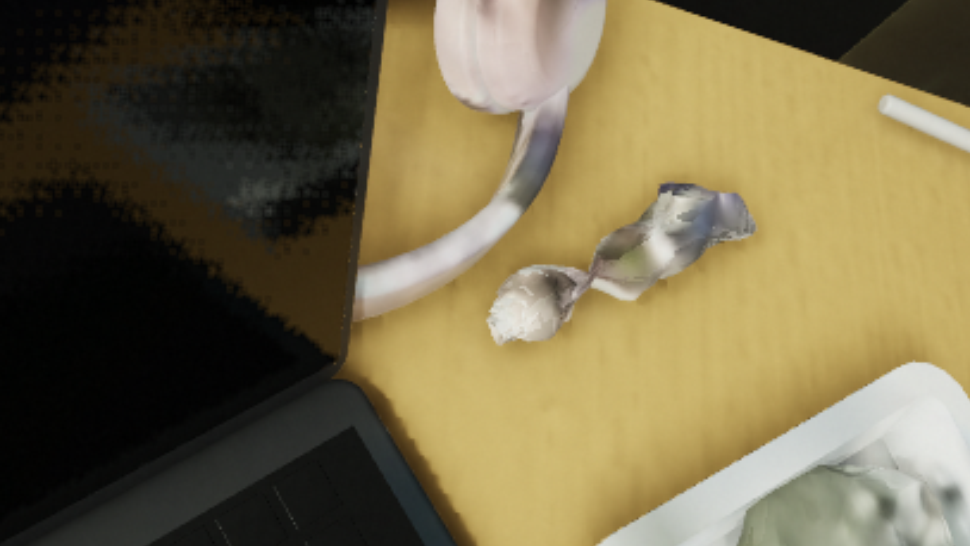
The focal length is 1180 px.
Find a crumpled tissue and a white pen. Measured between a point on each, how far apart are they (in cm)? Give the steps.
Crumpled tissue: pixel (556, 294), depth ≈ 41.2 cm
White pen: pixel (944, 127), depth ≈ 55.5 cm
Offset across the image ≈ 19.5 cm
Depth offset = 55.5 - 41.2 = 14.3 cm
Straight-line distance = sqrt(offset across the image^2 + depth offset^2) = sqrt(19.5^2 + 14.3^2) = 24.2 cm
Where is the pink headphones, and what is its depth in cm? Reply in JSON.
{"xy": [515, 58], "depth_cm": 41.6}
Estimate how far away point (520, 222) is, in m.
0.445
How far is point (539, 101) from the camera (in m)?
0.434
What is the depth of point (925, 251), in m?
0.527
